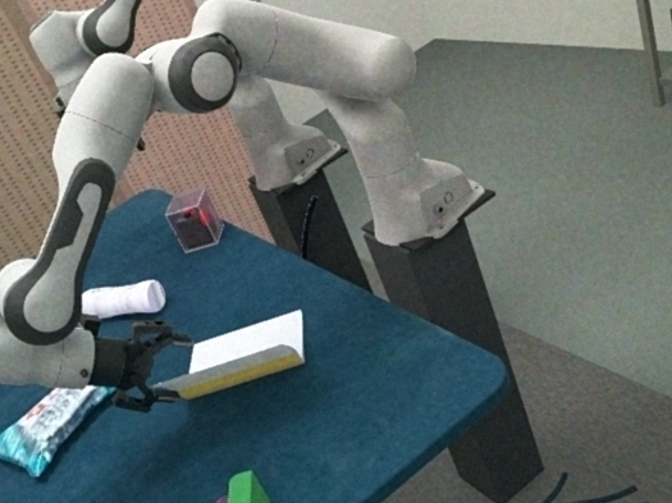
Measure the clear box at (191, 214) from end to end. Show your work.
Actual size ~ 13.7 cm
Opposite edges: (181, 193), (207, 246)
Size in pixels = sqrt((207 - 181)**2 + (246 - 193)**2) = 59 px
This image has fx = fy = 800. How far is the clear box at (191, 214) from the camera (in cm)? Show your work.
Depth = focal length * actual size / size in pixels = 800 * 13.7 / 59 = 185.8 cm
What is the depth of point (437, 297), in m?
1.530
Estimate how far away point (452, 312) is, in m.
1.561
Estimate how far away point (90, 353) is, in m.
1.163
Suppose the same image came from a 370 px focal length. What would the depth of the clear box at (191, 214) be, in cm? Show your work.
Depth = focal length * actual size / size in pixels = 370 * 13.7 / 59 = 85.9 cm
